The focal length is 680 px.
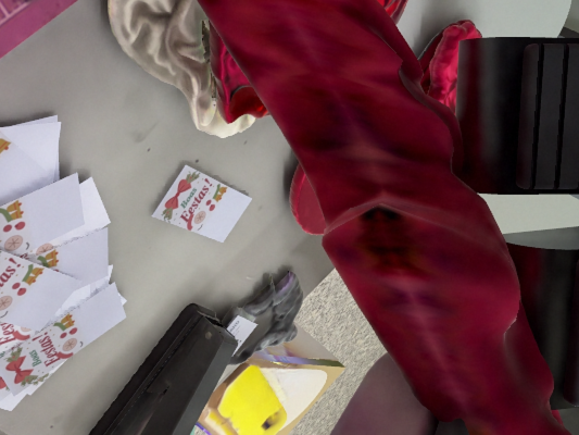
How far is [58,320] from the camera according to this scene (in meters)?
0.372

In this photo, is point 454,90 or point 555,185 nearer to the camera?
point 555,185

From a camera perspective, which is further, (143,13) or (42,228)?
(42,228)

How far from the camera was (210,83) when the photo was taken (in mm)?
326

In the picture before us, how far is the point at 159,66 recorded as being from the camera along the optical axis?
1.034ft

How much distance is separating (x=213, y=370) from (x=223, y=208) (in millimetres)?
111

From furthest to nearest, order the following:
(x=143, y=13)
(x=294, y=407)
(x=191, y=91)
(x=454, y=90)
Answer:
(x=294, y=407)
(x=454, y=90)
(x=191, y=91)
(x=143, y=13)

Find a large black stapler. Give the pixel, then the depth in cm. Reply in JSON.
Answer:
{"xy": [154, 407], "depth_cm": 45.9}

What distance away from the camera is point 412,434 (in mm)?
75

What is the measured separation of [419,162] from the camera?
94 mm

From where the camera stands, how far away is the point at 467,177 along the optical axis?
10.3 cm

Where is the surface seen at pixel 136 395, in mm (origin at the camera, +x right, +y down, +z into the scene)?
(-103, 120, 461)

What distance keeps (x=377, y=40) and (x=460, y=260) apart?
0.108 ft

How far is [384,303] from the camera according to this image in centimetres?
7.5

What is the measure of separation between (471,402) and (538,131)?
0.139ft

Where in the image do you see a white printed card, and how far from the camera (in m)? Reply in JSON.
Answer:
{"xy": [33, 286], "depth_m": 0.342}

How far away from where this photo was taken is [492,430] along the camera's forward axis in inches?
2.96

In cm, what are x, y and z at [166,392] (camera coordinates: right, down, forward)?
(-8.2, 11.6, 45.6)

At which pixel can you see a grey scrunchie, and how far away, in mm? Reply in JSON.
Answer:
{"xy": [274, 311], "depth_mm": 541}

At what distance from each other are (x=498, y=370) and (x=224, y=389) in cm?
56.1

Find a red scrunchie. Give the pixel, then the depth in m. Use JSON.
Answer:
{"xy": [489, 368], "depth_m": 0.077}
